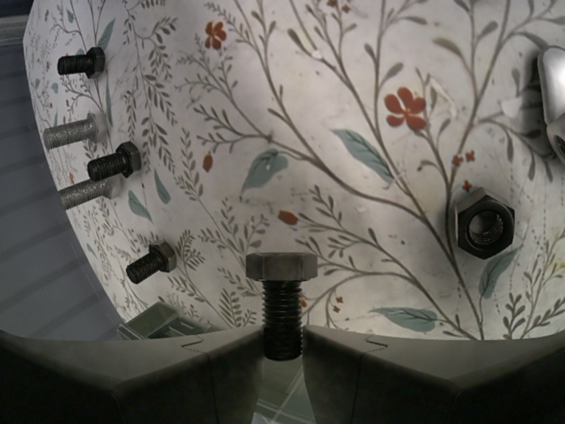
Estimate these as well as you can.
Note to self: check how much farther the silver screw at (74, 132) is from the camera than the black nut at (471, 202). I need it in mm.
77 mm.
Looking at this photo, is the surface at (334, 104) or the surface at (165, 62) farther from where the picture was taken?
The surface at (165, 62).
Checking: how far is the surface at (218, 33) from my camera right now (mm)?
108 mm.
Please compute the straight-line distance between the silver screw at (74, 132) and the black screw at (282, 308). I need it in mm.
186 mm.
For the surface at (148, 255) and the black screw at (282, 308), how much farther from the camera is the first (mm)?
93 mm.
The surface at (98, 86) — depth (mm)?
167 mm.
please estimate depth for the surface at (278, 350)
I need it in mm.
75 mm.
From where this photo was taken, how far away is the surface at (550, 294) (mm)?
76 mm.
